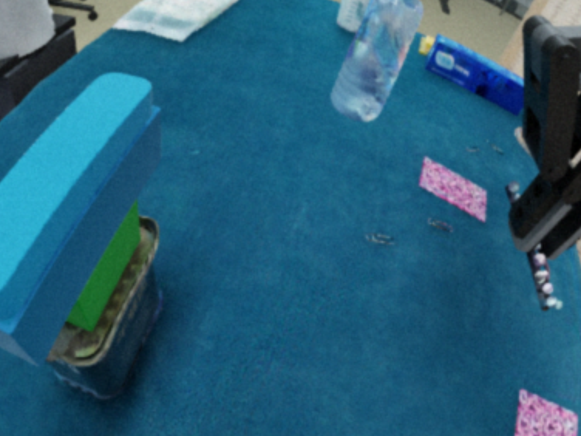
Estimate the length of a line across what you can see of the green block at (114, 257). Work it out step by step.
True size ≈ 6.5 cm
Endpoints: (78, 326), (138, 212)
Size in the image = √((138 − 78)² + (326 − 212)²) = 129 px
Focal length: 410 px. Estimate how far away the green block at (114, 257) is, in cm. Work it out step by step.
Depth = focal length × true size ÷ size in the image = 410 × 6.5 ÷ 129 = 20.7 cm
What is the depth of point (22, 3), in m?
0.393
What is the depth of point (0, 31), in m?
0.399
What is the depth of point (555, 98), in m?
0.099
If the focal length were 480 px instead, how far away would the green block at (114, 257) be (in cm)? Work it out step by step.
Depth = focal length × true size ÷ size in the image = 480 × 6.5 ÷ 129 = 24.2 cm
